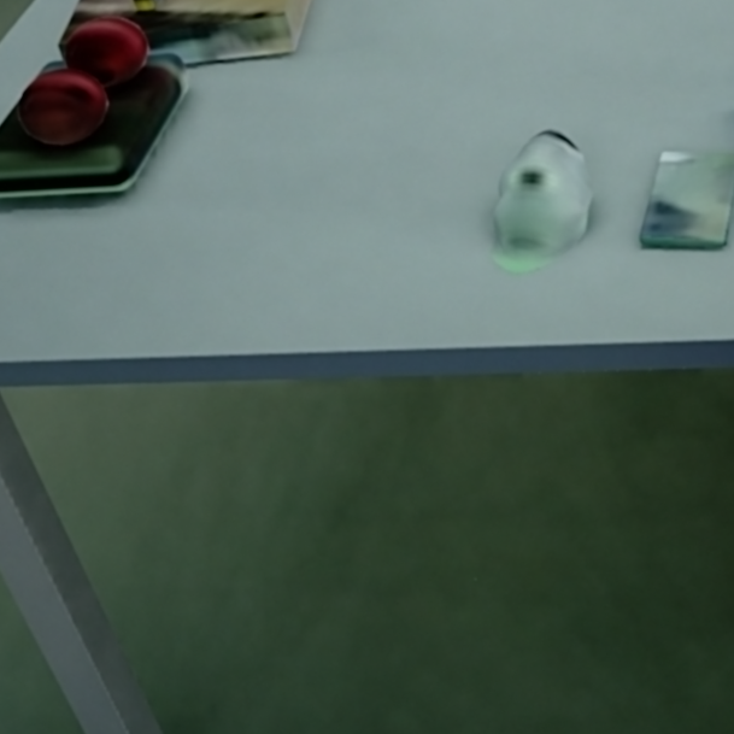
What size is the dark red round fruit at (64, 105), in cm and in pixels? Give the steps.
Actual size: about 7.3 cm
Edge pixels: (20, 120), (106, 92)
Apparent size = sqrt((106 - 20)^2 + (120 - 92)^2) = 90 px
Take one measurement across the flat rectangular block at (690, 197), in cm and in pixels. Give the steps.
Actual size: about 6.6 cm
Edge pixels: (651, 190), (733, 206)
Apparent size = sqrt((733 - 651)^2 + (206 - 190)^2) = 84 px
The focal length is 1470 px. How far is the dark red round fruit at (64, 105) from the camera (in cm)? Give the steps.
Distance from the camera = focal length * actual size / apparent size = 1470 * 7.3 / 90 = 119.2 cm
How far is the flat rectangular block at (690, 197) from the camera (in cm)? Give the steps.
Distance from the camera = focal length * actual size / apparent size = 1470 * 6.6 / 84 = 115.5 cm
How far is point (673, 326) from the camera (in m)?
1.004
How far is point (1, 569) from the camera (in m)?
1.364
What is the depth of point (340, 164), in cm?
123.2
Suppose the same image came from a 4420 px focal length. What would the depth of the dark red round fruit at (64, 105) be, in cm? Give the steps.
Distance from the camera = focal length * actual size / apparent size = 4420 * 7.3 / 90 = 358.5 cm
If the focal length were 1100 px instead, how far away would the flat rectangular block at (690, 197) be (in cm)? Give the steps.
Distance from the camera = focal length * actual size / apparent size = 1100 * 6.6 / 84 = 86.4 cm
